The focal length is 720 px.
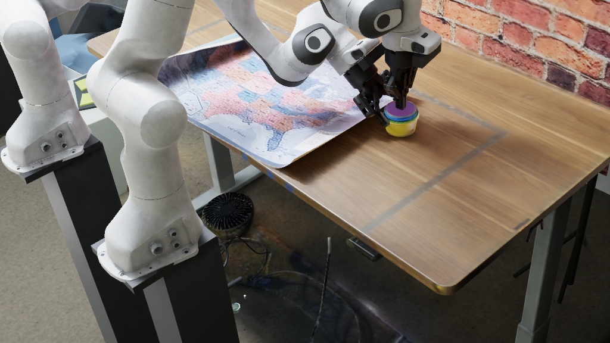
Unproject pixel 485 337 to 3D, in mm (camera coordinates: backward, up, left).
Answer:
(-2317, -537, -583)

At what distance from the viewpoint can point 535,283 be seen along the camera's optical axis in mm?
1749

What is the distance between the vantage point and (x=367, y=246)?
148.9 centimetres

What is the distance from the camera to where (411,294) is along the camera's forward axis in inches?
97.79

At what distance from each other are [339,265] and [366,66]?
1129 millimetres

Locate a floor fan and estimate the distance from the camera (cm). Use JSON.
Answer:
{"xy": [227, 223], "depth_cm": 273.0}

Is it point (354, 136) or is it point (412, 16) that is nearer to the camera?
point (412, 16)

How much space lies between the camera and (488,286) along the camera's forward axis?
2487mm

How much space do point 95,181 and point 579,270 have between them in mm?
1673

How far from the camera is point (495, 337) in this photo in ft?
7.592

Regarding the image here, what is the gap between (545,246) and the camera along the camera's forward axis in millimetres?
1661

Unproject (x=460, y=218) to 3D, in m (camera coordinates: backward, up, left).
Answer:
(-1.497, -0.099, -0.326)

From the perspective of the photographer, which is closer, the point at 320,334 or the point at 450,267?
the point at 450,267

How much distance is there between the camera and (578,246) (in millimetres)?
2225

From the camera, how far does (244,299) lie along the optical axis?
8.282 ft

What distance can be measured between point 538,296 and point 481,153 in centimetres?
39.8

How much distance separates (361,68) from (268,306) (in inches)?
43.17
